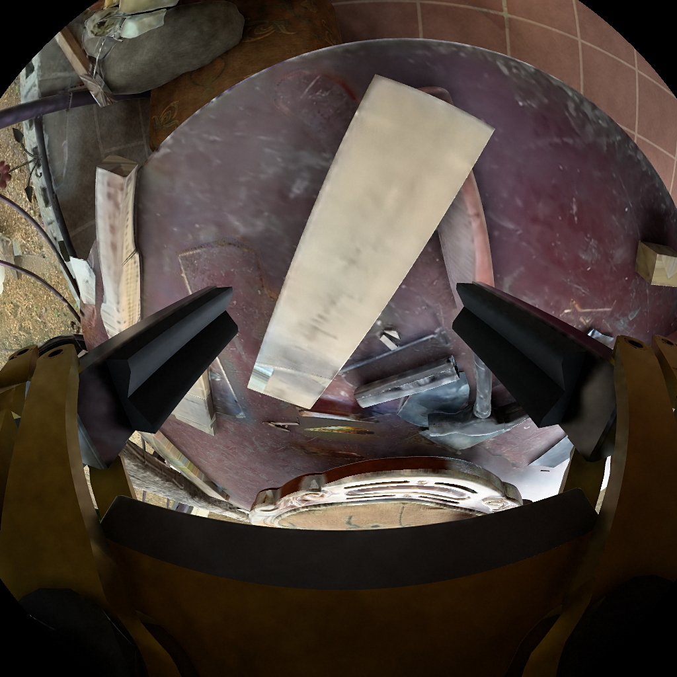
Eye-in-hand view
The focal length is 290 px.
Camera-to-grey half-round strip near 438,374 range? Answer in a sentence.

Along the camera's viewing axis, the grey half-round strip near 438,374 is 25.6 cm out.

Give me the depth of the small tan wooden block near 649,263. Answer in a sentence.

The small tan wooden block near 649,263 appears at a camera distance of 13.4 cm.

how far is it the small tan wooden block near 649,263 to the pale wooden slat near 322,291
Answer in a sentence.

The distance from the small tan wooden block near 649,263 to the pale wooden slat near 322,291 is 28.8 cm.

